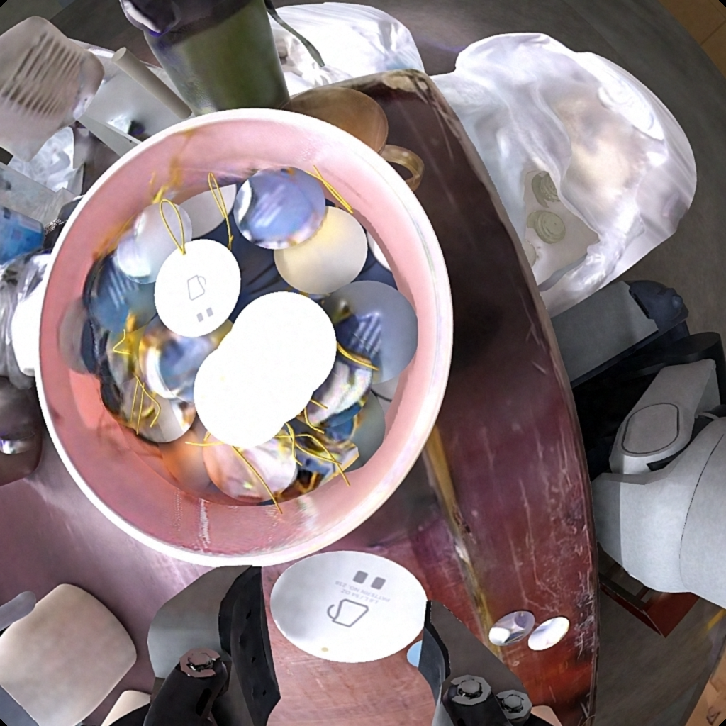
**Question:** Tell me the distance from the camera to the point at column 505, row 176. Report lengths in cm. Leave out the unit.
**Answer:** 36.2

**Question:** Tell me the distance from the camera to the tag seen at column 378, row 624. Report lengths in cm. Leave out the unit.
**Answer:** 9.4

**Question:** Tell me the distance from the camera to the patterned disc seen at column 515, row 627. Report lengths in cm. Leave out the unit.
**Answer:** 26.9

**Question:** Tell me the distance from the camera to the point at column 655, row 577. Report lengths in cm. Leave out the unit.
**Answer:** 26.1

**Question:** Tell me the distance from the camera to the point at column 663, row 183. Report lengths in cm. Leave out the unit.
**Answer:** 34.4

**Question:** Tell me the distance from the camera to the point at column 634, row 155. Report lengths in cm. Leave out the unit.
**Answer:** 35.0

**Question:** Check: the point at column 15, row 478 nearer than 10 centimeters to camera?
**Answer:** No.

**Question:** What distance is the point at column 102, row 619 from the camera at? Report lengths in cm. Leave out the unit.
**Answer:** 25.0

